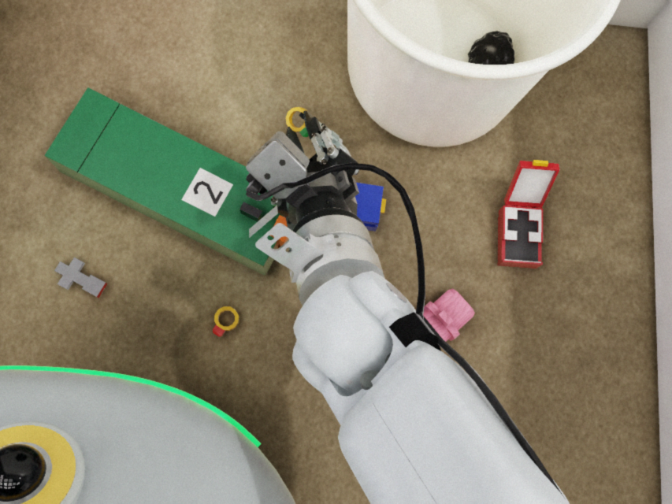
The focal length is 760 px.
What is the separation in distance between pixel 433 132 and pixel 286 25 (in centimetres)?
23.5

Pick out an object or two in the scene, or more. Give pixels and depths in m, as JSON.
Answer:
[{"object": "red case", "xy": [534, 181], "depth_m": 0.838}, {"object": "grey cross", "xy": [75, 274], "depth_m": 0.838}]

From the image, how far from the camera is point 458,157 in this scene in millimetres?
899

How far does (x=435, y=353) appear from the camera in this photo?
53.4 cm

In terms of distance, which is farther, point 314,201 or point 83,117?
point 83,117

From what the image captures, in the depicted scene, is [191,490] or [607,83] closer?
[191,490]

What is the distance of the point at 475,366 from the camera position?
2.781 feet

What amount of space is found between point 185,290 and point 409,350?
0.373 metres

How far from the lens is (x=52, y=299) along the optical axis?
33.02 inches

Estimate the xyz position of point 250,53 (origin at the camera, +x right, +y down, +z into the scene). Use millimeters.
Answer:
(-102, -237, 913)

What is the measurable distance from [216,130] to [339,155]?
0.225 meters

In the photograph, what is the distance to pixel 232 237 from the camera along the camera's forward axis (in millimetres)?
806

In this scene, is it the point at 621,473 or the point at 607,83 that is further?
the point at 607,83

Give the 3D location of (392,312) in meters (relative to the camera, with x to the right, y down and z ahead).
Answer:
(0.043, 0.045, 0.573)

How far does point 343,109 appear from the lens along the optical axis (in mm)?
904

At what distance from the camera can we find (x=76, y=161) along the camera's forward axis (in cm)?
81.5

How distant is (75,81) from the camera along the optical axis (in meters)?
0.893

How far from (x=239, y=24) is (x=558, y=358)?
54.2 centimetres
